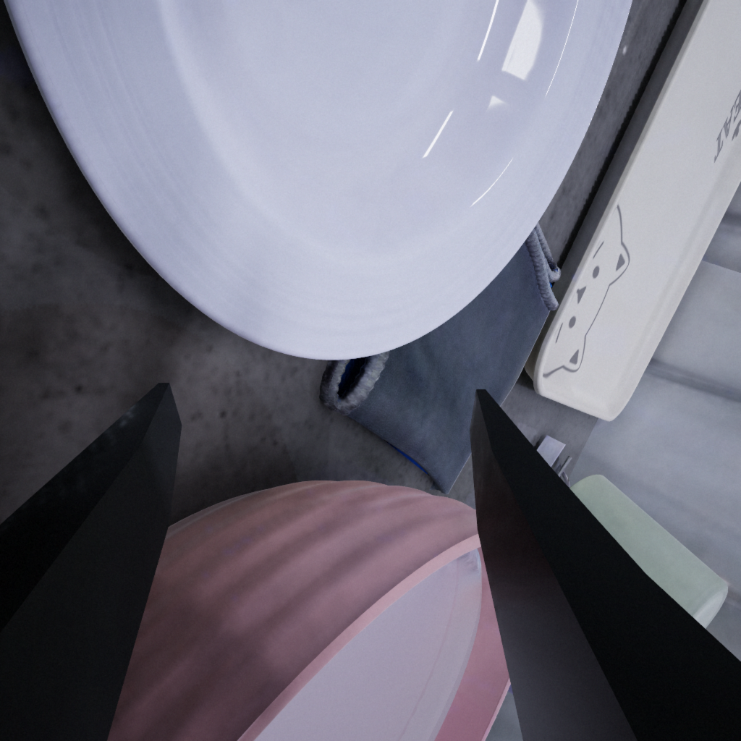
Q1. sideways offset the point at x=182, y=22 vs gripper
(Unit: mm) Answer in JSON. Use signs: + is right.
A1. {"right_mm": -33}

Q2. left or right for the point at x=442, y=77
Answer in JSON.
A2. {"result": "right"}

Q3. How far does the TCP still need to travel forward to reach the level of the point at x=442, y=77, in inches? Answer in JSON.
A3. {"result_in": 6.3}

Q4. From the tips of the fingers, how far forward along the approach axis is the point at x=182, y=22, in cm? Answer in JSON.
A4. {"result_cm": 8.2}

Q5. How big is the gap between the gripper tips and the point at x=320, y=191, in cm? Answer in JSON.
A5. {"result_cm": 10.6}

